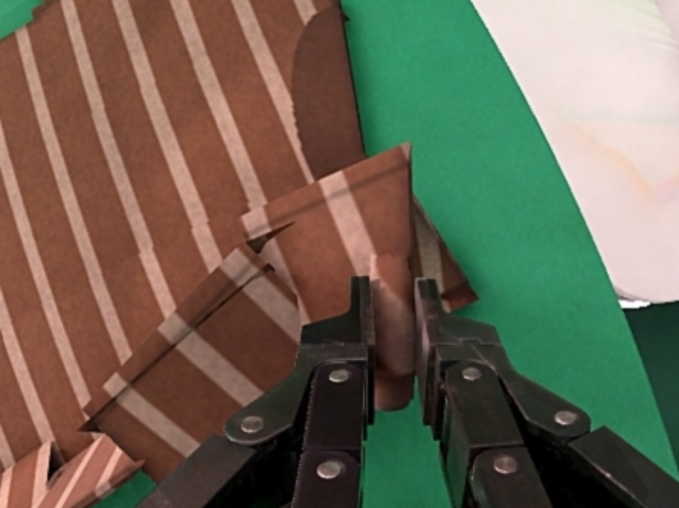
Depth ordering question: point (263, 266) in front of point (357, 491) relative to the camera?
No
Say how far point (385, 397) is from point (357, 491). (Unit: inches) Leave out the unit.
2.8
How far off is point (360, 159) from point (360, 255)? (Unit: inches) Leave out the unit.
3.5
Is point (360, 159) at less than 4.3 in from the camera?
No
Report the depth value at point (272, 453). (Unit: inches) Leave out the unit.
4.1
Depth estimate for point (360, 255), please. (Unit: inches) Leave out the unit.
6.8
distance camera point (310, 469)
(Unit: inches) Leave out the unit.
3.7
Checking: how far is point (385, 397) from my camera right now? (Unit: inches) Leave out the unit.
6.3
